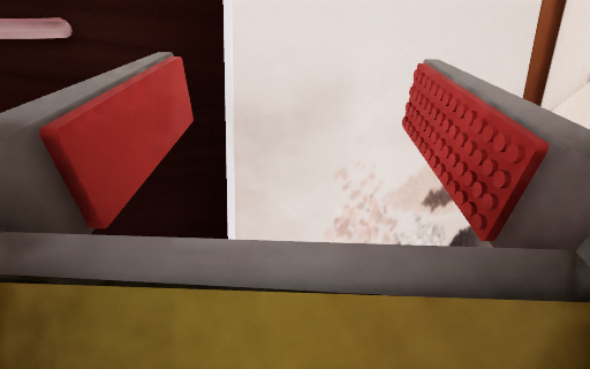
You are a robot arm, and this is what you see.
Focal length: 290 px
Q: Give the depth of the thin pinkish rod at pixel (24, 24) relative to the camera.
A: 123mm
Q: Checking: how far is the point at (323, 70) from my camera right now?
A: 125mm
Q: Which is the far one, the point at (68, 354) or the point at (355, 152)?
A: the point at (355, 152)
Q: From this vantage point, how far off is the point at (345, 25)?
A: 125mm
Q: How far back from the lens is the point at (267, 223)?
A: 128mm
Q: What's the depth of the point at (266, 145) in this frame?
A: 120mm
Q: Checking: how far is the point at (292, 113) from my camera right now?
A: 123mm
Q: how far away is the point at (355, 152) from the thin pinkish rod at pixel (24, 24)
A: 156mm
